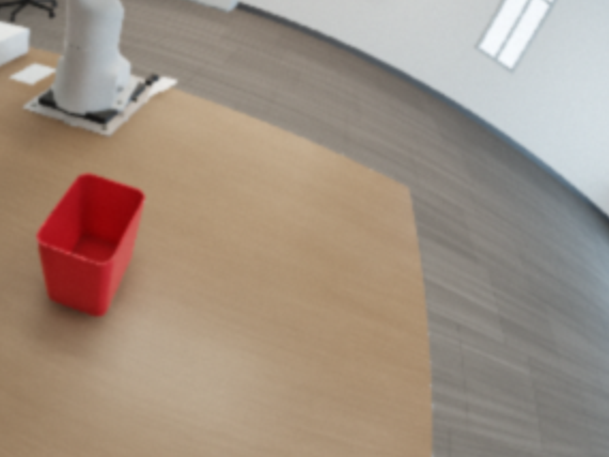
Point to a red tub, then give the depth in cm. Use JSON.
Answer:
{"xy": [99, 238], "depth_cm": 53.2}

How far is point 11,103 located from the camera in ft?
2.187

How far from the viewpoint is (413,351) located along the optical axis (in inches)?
25.66

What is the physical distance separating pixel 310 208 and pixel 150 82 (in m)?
0.505

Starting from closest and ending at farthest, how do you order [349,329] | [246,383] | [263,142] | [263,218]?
[246,383] → [349,329] → [263,218] → [263,142]

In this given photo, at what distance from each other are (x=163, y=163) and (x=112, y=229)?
23.2 cm

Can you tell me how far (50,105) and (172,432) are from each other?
693 millimetres

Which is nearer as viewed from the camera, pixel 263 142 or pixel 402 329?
pixel 402 329

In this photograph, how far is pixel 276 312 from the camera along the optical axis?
1.921 ft

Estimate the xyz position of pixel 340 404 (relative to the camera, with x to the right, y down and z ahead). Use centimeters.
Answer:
(5.7, 24.1, 52.1)

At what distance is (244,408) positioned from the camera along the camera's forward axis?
0.458 meters

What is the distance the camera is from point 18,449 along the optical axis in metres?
0.297

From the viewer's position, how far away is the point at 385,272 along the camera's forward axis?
0.765 metres

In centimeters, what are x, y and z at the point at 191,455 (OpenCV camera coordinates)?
(-11.9, 25.6, 38.7)

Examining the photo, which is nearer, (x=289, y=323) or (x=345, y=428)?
(x=345, y=428)

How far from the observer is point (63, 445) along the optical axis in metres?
0.327

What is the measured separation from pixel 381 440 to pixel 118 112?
789 mm

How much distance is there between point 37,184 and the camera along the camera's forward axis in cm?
55.4
